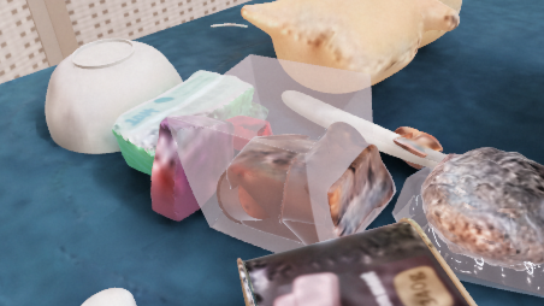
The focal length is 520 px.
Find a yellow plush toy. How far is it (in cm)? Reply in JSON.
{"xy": [377, 31], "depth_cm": 37.1}
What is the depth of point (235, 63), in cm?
51.4
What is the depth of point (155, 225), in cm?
33.1
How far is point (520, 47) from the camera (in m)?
0.492
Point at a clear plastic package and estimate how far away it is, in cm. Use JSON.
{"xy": [289, 168], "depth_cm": 24.3}
